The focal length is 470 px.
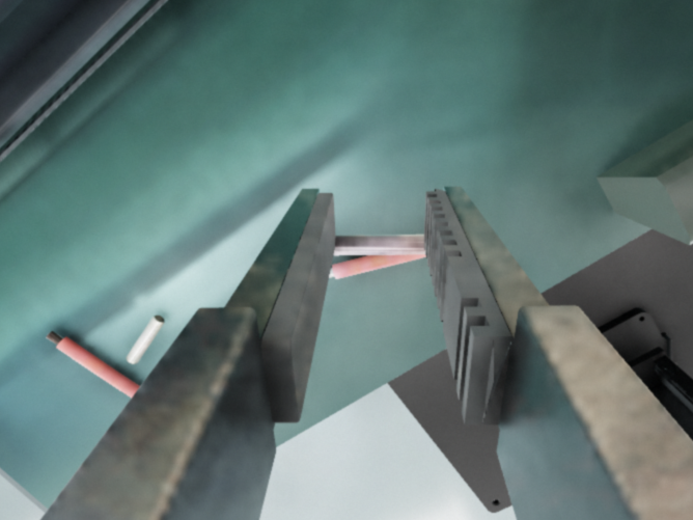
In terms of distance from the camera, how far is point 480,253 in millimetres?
65

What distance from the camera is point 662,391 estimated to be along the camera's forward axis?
1.771ft

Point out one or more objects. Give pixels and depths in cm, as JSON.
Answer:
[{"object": "dark grey tray", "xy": [4, 105], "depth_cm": 11.5}, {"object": "stray wire", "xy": [99, 368], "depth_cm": 16.9}]

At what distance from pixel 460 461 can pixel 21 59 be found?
70.4 centimetres

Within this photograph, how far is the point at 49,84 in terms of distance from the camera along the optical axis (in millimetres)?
113

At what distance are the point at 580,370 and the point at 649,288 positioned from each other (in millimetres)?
650

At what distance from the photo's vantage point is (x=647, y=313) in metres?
0.57

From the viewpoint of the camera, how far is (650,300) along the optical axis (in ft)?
1.89

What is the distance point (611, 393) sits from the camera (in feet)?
0.11

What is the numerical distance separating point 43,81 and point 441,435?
0.66 m

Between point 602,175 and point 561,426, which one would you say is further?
point 602,175

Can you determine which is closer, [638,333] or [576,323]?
[576,323]

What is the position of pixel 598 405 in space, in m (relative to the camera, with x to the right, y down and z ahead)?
(0.018, 0.010, 0.031)

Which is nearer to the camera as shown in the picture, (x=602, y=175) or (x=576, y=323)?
(x=576, y=323)

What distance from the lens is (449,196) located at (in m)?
0.09

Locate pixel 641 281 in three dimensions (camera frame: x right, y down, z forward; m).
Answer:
(0.372, 0.029, 0.570)

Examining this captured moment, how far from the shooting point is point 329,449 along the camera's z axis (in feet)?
3.55

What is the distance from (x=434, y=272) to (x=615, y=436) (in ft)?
0.17
